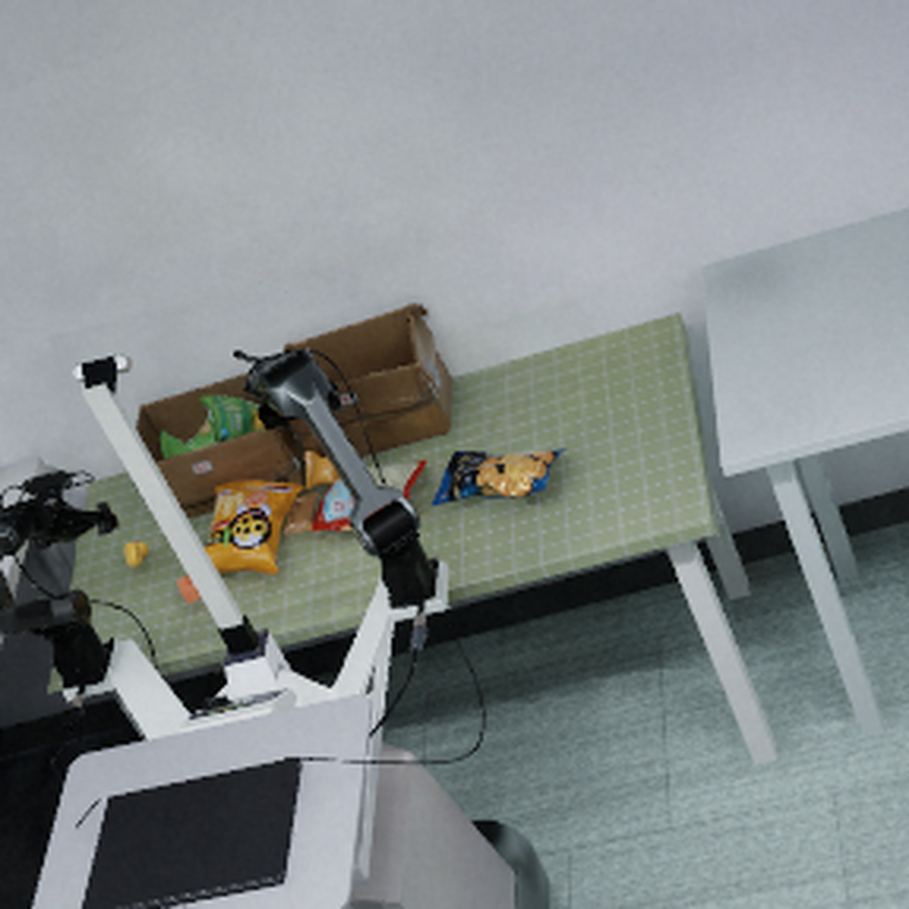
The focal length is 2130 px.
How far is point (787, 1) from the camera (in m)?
3.597
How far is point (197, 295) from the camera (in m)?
4.005
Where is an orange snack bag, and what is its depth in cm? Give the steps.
Position in the image: (244, 544)
Opposite edges: (212, 521), (280, 532)
Apparent size = √((280 - 212)² + (532 - 521)²) = 69 px
Actual size ≈ 12.8 cm
Depth = focal length × actual size / apparent size = 2130 × 12.8 / 69 = 395.1 cm
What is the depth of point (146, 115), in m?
3.768
